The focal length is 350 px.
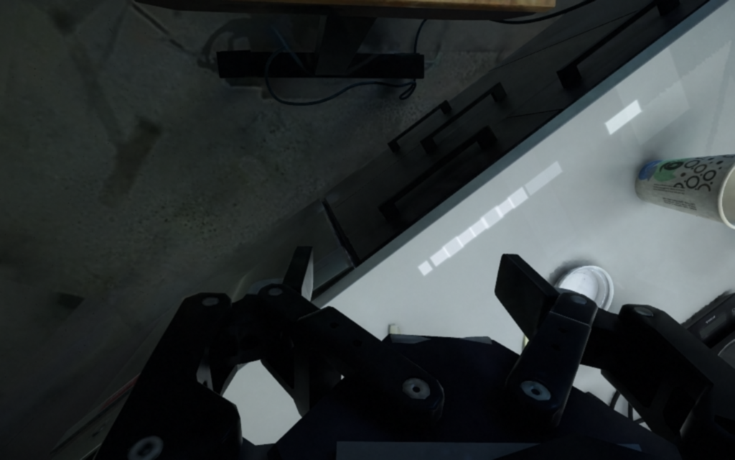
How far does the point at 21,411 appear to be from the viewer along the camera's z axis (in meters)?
1.26

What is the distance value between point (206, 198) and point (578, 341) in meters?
1.29

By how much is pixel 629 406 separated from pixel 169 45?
1.45 meters

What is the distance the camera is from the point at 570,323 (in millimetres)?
98

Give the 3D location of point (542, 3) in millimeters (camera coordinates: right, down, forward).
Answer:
(265, -343, 532)

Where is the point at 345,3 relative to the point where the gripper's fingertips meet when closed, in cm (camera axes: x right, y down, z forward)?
(-4.9, -33.4, 32.5)

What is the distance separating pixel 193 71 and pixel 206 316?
126.8cm

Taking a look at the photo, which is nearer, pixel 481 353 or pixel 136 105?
pixel 481 353

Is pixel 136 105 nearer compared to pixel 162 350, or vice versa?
pixel 162 350

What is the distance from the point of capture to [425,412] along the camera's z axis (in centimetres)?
6.8

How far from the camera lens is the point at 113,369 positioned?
0.94m

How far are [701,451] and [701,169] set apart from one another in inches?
18.53

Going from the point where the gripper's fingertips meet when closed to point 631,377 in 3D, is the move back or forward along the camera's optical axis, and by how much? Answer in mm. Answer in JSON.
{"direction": "back", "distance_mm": 56}

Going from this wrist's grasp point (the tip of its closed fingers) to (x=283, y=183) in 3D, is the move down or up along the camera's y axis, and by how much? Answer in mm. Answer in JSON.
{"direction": "up", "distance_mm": 179}

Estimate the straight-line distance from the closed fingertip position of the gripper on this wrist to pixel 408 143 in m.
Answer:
0.91

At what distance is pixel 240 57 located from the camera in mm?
1018

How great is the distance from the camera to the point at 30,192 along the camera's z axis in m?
1.12

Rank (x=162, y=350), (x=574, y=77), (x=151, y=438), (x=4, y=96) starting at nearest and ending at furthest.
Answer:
(x=151, y=438), (x=162, y=350), (x=574, y=77), (x=4, y=96)

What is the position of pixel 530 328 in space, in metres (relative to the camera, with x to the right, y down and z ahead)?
(0.062, 0.037, 0.134)

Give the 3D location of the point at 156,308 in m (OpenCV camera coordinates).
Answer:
(-0.763, 0.284, 1.269)

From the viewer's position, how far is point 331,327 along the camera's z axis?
0.09m

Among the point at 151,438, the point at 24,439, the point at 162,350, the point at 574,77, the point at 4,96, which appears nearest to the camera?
the point at 151,438

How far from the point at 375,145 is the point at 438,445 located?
4.174ft

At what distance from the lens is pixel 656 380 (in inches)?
4.30

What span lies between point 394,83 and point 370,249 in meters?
0.94

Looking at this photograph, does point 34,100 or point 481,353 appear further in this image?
point 34,100

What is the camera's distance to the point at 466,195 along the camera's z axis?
450 mm
